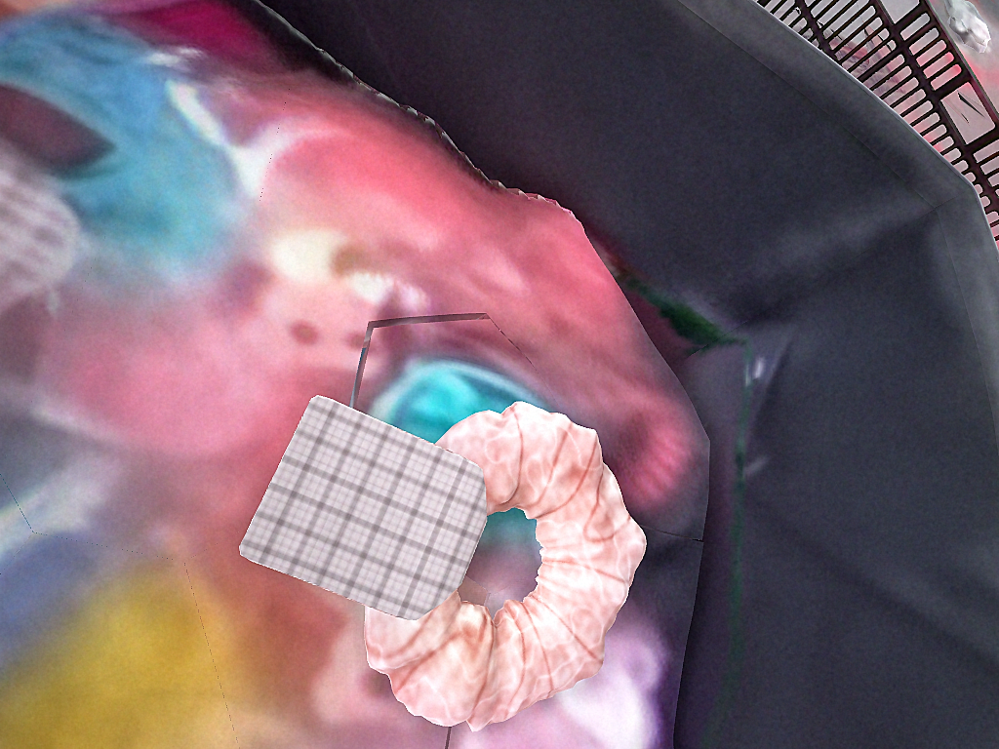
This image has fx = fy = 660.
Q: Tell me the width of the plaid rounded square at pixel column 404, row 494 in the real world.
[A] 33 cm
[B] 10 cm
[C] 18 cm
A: B
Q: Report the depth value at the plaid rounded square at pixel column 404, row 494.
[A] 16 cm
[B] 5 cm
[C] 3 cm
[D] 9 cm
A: A
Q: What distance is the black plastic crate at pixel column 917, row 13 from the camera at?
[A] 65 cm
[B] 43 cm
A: A
